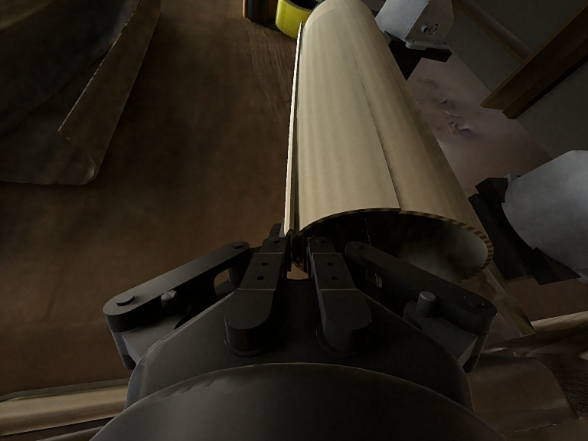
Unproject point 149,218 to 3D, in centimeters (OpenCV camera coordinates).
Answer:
(-14.8, -0.2, 22.8)

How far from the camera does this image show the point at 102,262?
0.200 metres

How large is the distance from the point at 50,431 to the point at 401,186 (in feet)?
0.871

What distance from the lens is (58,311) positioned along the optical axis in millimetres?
176

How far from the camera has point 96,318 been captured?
0.180 meters

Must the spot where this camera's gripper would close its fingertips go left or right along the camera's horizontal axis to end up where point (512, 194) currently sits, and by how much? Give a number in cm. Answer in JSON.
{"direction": "right", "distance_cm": 33.5}

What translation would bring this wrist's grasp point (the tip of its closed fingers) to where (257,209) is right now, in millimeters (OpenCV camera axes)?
(-45, -22, 109)

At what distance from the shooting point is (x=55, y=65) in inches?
9.14

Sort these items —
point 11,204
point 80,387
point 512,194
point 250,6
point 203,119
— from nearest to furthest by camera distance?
point 80,387, point 11,204, point 203,119, point 512,194, point 250,6

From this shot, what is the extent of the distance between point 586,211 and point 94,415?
1.642 ft

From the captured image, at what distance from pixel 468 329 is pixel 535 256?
37.4 centimetres

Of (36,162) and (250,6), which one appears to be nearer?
(36,162)

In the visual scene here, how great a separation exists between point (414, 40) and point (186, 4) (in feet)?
1.820

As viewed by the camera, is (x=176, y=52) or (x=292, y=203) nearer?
(x=292, y=203)

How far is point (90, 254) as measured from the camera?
7.90 inches

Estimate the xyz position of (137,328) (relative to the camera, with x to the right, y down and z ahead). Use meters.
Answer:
(-0.051, 0.035, 0.072)

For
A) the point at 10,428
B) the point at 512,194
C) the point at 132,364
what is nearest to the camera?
the point at 132,364

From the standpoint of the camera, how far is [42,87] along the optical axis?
0.228 m

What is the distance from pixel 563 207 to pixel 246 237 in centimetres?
40.0

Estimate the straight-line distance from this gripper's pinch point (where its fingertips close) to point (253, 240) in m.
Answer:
0.102

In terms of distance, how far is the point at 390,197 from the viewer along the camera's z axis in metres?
0.101

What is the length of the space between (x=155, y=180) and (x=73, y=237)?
8.9 cm

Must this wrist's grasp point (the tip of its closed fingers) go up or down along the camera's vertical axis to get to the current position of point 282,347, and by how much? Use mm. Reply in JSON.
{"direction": "down", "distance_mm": 24}

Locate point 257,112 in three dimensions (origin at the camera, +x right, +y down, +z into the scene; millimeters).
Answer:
(-57, -168, 346)

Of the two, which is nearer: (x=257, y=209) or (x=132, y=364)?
(x=132, y=364)

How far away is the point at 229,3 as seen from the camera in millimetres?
501

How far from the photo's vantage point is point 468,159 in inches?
63.90
